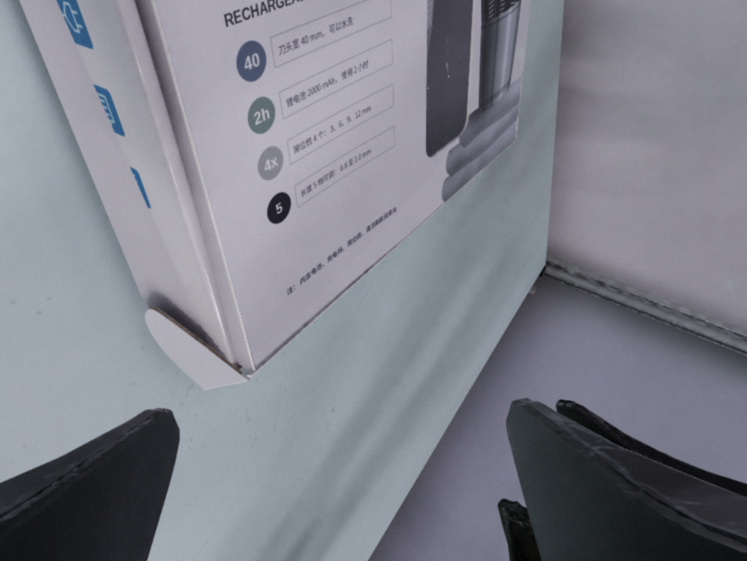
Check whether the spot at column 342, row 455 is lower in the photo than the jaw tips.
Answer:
Yep
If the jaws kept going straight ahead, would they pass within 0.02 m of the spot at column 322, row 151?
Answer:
Yep
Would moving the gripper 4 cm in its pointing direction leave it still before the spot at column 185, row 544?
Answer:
Yep
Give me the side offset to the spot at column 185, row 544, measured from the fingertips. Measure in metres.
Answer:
0.111 m to the left
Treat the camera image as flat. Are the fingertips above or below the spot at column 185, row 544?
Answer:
Above
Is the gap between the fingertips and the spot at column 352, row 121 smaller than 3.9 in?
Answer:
Nope
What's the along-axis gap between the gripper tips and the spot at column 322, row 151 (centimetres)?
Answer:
Approx. 12.4 cm
